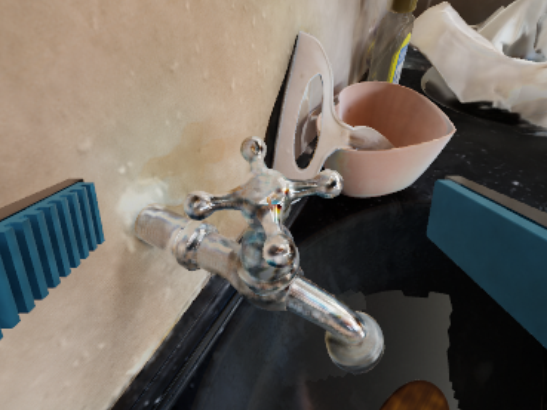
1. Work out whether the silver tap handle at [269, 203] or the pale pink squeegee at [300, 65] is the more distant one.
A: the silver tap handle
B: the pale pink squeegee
B
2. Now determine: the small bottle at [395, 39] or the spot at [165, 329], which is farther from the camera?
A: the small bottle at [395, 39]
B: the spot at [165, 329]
A
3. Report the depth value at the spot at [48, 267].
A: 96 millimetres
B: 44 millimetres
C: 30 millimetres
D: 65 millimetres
D
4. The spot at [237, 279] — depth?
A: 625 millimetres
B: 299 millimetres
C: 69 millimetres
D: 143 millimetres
D
